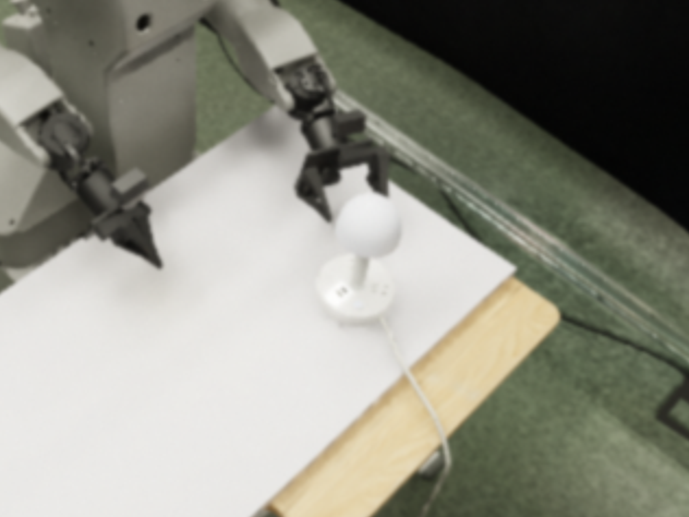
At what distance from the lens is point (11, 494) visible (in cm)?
109.7

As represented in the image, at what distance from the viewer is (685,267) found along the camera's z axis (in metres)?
2.271

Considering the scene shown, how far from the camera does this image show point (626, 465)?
1918 mm

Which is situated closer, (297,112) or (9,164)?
(297,112)

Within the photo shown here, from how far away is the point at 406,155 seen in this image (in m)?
2.351

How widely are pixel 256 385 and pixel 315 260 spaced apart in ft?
0.778

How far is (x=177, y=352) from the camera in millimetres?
1257

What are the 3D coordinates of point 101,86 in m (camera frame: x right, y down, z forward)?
(-0.368, -0.262, 1.356)

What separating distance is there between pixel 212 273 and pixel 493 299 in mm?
422

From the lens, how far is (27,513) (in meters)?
1.084

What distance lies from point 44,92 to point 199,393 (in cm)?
46.6

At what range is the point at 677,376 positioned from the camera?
2071mm

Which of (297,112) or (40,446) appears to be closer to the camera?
(40,446)

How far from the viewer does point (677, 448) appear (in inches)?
77.11

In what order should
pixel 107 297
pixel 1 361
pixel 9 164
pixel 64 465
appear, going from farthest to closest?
pixel 9 164 → pixel 107 297 → pixel 1 361 → pixel 64 465

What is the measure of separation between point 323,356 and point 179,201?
356 millimetres

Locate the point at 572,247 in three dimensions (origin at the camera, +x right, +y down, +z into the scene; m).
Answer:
(0.535, -0.025, 2.269)
